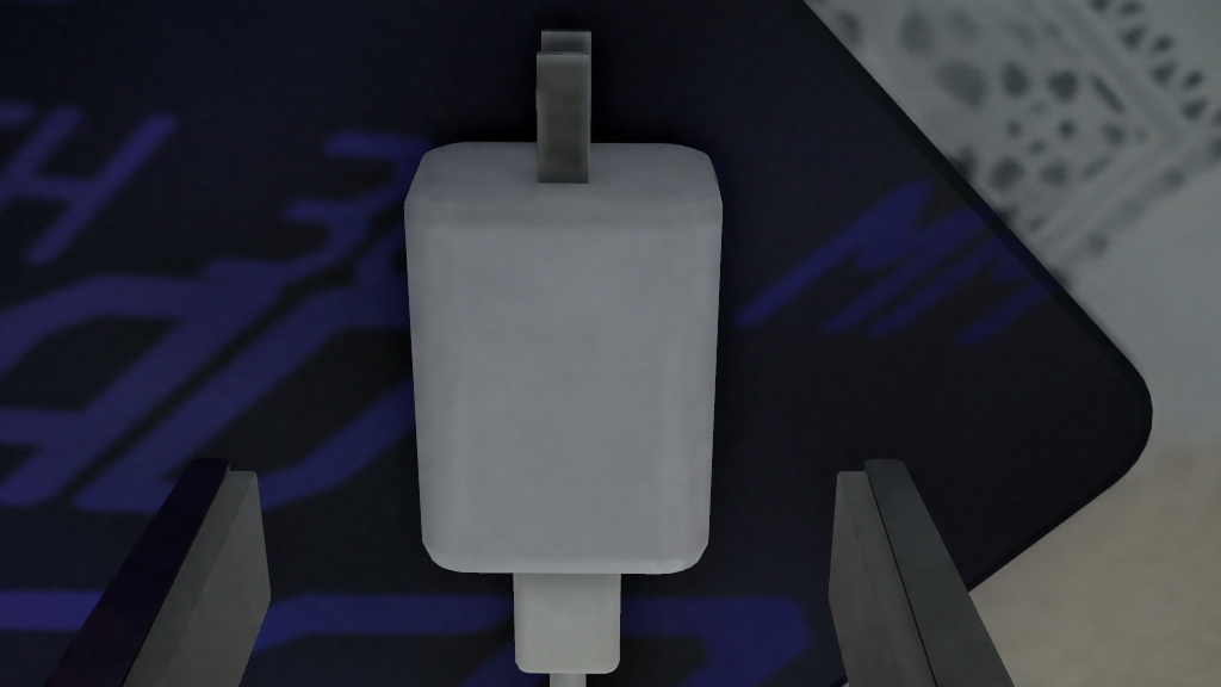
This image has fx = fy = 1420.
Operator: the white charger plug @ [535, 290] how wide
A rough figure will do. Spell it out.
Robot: four centimetres
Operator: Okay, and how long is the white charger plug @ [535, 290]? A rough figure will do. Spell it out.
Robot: seven centimetres
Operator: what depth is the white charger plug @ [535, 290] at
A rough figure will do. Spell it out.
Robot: seventeen centimetres
